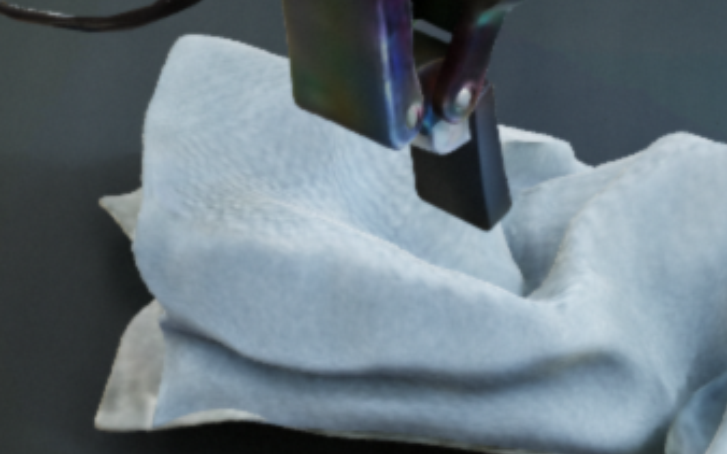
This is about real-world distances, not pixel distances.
A straight line from the spot at pixel (420, 186) to the spot at pixel (588, 13) would be 0.29 m long.
Between the spot at pixel (588, 13) and the spot at pixel (426, 396), the lens is nearest to the spot at pixel (426, 396).
The camera sees the spot at pixel (78, 132) at a depth of 1.33 m.
